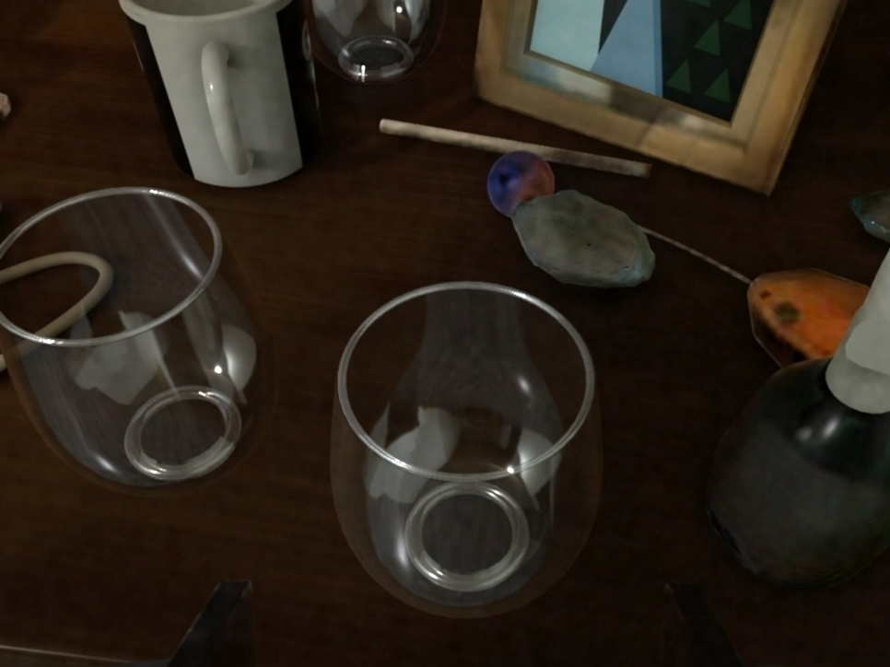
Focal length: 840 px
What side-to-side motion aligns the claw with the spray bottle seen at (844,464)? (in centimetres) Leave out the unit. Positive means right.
11.1
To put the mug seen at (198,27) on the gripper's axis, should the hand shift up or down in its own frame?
up
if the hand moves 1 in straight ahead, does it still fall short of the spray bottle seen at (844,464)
yes
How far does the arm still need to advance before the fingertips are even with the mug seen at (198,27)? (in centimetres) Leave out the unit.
20.5
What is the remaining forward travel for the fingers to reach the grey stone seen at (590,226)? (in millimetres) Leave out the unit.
170
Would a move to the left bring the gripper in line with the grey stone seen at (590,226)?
no
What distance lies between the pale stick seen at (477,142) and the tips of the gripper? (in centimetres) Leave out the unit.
30.3
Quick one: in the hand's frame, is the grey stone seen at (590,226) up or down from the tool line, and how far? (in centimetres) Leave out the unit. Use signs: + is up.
7.2
